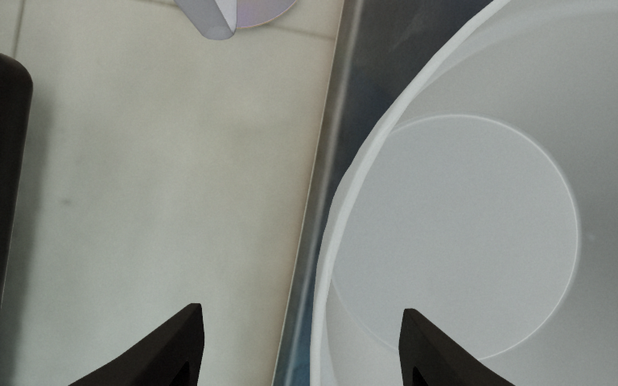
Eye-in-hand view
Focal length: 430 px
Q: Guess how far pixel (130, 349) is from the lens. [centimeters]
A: ~8.4 centimeters
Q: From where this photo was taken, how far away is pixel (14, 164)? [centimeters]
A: ~36.8 centimeters
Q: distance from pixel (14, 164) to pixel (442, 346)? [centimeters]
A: ~40.0 centimeters
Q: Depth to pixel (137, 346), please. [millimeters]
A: ~85 millimeters
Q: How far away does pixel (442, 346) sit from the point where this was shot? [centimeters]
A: ~8.9 centimeters
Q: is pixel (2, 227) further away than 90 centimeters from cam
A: no
